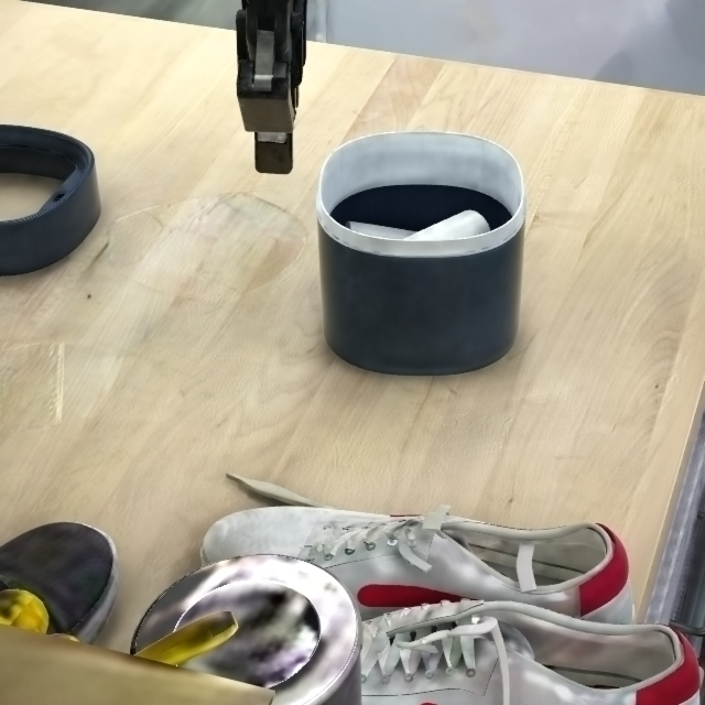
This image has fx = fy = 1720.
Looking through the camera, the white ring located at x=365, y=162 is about 114.8 cm away.
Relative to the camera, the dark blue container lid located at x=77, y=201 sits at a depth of 121.7 cm.
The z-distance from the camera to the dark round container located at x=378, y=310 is 107.6 cm.
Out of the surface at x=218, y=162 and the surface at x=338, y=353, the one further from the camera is the surface at x=218, y=162.
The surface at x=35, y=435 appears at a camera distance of 106.8 cm.
